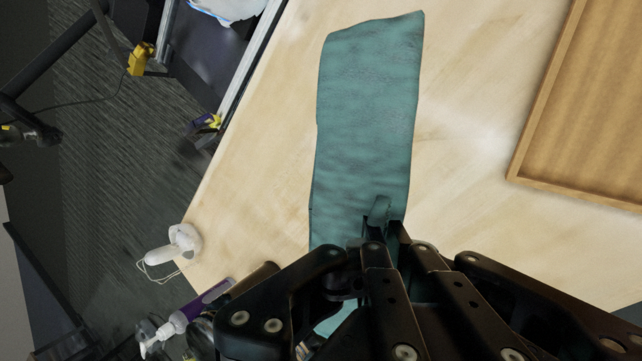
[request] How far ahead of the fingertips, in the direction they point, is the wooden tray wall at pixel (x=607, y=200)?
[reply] approximately 112mm
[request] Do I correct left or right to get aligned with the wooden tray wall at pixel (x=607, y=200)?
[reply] right
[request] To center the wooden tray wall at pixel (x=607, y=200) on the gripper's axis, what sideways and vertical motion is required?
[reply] right 252mm, down 21mm
